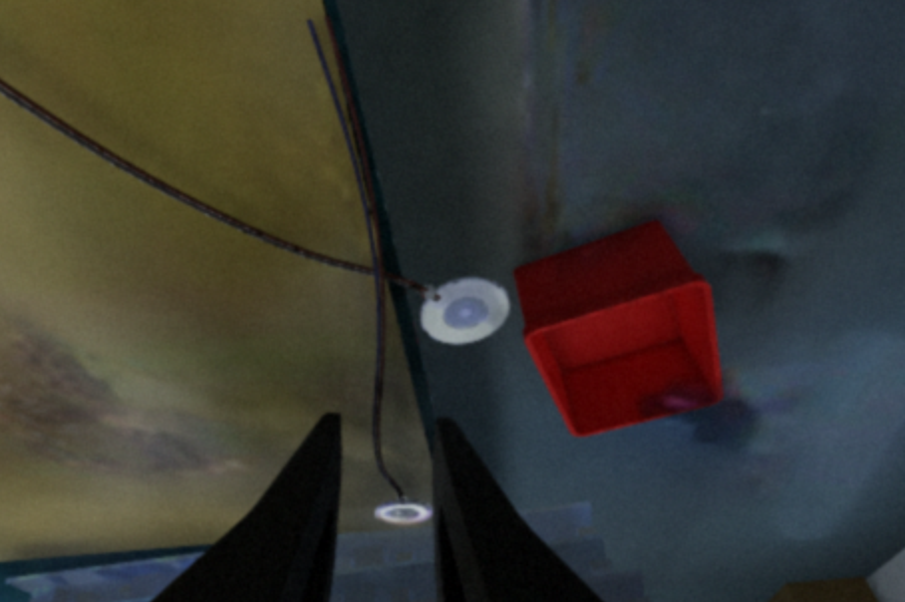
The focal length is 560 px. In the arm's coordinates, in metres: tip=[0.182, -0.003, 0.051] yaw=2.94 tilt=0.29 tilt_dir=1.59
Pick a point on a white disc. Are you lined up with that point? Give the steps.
White disc: at (399, 515)
Where the gripper would land: (385, 389)
Offset right in the picture ≈ 0.005 m
Offset up in the picture ≈ -0.060 m
Picture right, in the arm's axes = (cos(yaw), sin(yaw)) = (cos(2.94), sin(2.94)) = (-0.980, 0.200)
Picture up, in the arm's axes = (-sin(yaw), cos(yaw)) = (-0.200, -0.980)
Move = offset right * picture right + offset up * picture up = 0.005 * (-0.980, 0.200) + (-0.060) * (-0.200, -0.980) = (0.007, 0.060) m
Goal = tip + move = (0.182, -0.003) + (0.007, 0.060) = (0.189, 0.057) m
Distance to move = sqrt(0.007^2 + 0.060^2) = 0.060 m
Lined up (within 0.02 m)? 0.060 >= 0.02, so no
